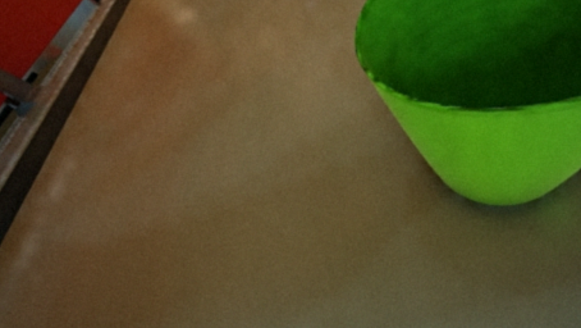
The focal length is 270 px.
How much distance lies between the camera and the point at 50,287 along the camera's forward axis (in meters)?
0.29

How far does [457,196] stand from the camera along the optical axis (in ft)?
0.40

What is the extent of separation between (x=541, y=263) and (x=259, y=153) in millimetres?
174

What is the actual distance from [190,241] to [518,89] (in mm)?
222

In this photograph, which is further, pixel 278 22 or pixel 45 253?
pixel 45 253

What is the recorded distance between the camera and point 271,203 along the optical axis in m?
0.18

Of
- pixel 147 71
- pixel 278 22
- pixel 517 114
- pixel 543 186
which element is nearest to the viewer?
pixel 517 114

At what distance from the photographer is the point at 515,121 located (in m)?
0.05

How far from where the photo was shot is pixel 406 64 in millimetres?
105

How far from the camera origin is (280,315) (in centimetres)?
14.6

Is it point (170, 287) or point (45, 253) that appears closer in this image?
point (170, 287)

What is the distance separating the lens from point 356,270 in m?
0.13

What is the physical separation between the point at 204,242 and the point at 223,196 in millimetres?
35

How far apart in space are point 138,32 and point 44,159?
31.9cm

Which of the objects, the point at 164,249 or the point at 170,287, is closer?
the point at 170,287

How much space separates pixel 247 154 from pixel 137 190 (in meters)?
0.14

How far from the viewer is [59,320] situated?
0.25m

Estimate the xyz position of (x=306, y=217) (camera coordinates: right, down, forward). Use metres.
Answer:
(0.011, 0.031, 0.164)

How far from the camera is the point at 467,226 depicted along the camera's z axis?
116 mm

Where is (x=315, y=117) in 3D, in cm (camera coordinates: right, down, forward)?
(2.0, -3.6, 19.9)

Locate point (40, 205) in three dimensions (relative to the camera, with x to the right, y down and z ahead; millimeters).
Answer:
(-344, 55, 411)

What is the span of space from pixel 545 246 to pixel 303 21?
264 mm

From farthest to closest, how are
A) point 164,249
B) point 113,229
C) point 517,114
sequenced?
point 113,229, point 164,249, point 517,114
